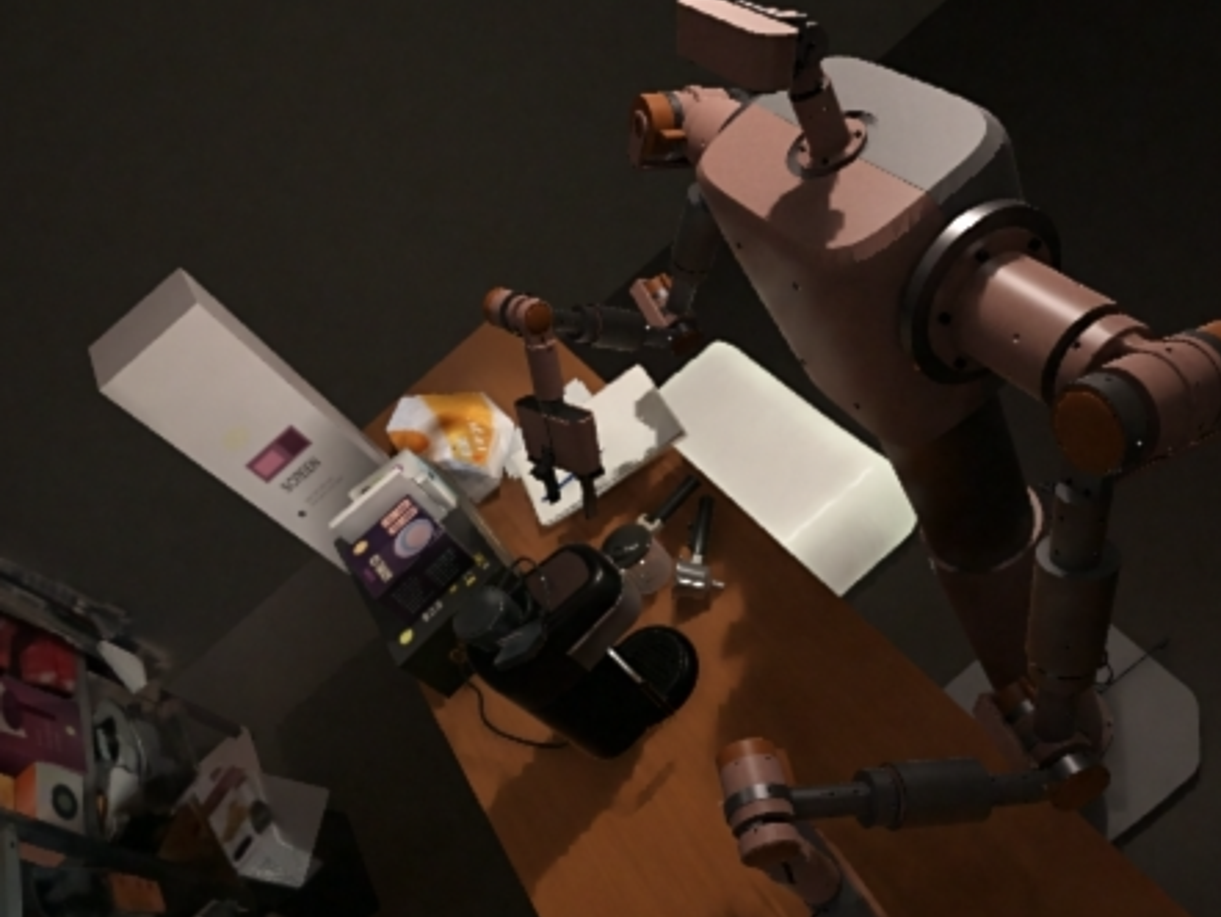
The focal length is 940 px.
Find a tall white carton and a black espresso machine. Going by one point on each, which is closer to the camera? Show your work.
Tall white carton: pixel (272, 435), depth ~ 159.7 cm
Black espresso machine: pixel (611, 603), depth ~ 119.9 cm
Depths: 119.9 < 159.7
Closer to the camera: black espresso machine
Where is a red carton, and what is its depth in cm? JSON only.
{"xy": [51, 667], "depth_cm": 254.8}
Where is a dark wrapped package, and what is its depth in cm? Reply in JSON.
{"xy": [106, 901], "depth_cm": 214.0}
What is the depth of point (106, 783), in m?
2.54
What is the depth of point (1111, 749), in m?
1.92
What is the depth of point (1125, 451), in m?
0.67
